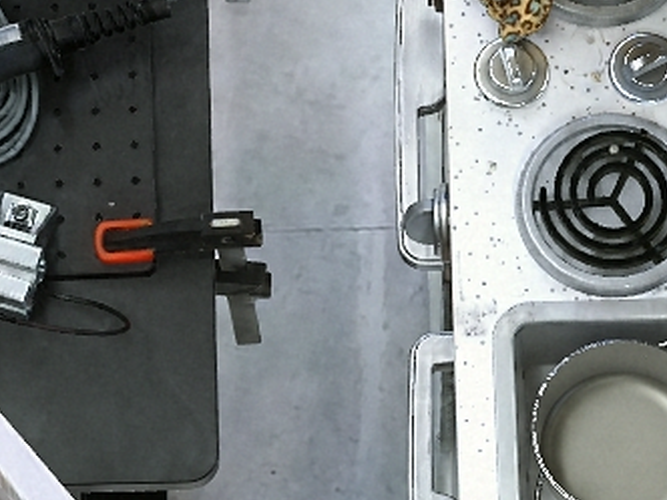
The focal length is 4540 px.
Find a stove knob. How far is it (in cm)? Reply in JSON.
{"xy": [517, 75], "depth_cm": 318.9}
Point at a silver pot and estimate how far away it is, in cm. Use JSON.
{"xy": [633, 440], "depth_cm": 320.0}
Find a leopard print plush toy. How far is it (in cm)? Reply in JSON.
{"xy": [523, 5], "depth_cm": 319.5}
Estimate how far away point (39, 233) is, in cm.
295.9
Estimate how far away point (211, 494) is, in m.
3.69
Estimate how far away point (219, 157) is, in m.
3.78
